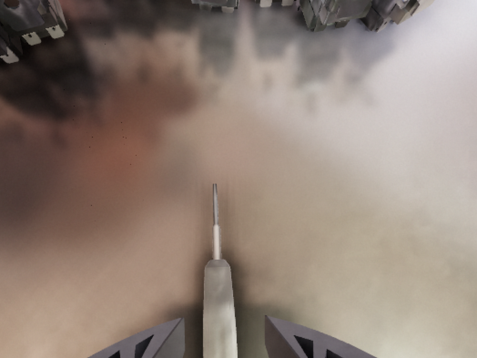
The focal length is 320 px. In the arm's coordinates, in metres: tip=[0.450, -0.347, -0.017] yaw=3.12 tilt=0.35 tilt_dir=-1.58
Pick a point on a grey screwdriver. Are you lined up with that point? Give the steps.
Grey screwdriver: pixel (220, 301)
Going straight down, the gripper lands at: (224, 342)
Error right in the picture ~ -0.001 m
Error up in the picture ~ 0.014 m
Picture right, in the arm's axes = (cos(yaw), sin(yaw)) = (cos(3.12), sin(3.12)) = (-1.000, 0.022)
Picture up, in the arm's axes = (-sin(yaw), cos(yaw)) = (-0.022, -1.000)
Move = error right * picture right + error up * picture up = -0.001 * (-1.000, 0.022) + 0.014 * (-0.022, -1.000) = (0.001, -0.014) m
Target = tip + move = (0.450, -0.347) + (0.001, -0.014) = (0.451, -0.361) m
Distance to move = sqrt(0.001**2 + (-0.014)**2) = 0.014 m
Lined up (within 0.02 m)? 0.014 < 0.02, so yes
